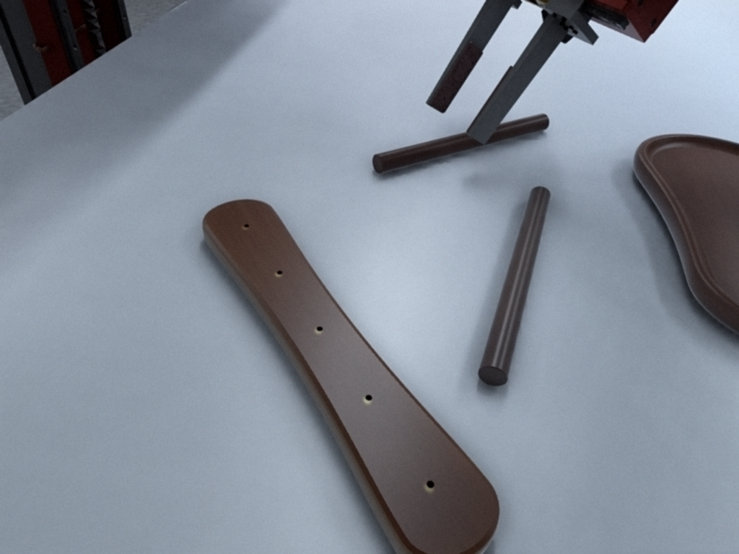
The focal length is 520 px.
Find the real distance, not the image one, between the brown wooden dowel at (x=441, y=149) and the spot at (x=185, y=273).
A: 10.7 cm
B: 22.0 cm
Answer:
B: 22.0 cm
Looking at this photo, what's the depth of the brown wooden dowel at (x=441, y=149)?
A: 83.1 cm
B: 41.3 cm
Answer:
B: 41.3 cm
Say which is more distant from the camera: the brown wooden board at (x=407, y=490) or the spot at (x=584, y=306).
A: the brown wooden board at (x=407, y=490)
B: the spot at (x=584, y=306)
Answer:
B: the spot at (x=584, y=306)
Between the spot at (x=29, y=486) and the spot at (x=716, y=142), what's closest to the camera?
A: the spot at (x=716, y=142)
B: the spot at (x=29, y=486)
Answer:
B: the spot at (x=29, y=486)
